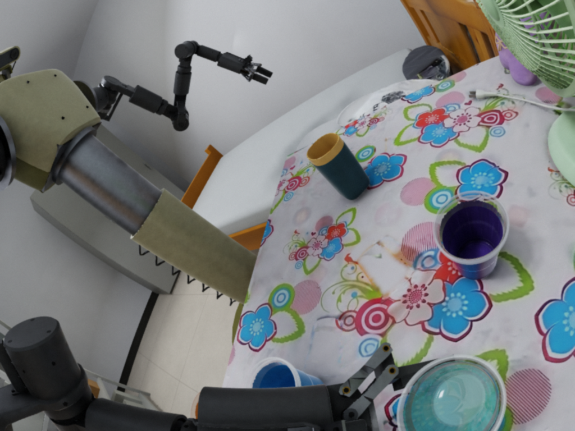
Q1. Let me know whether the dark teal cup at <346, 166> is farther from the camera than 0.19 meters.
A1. yep

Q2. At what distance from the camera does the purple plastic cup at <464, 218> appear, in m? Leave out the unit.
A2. 0.228

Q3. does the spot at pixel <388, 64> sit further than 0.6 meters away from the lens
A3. yep

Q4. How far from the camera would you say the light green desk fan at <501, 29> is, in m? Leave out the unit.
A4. 0.137

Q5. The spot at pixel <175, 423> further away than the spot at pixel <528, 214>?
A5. nope

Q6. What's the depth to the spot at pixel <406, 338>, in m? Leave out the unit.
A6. 0.238

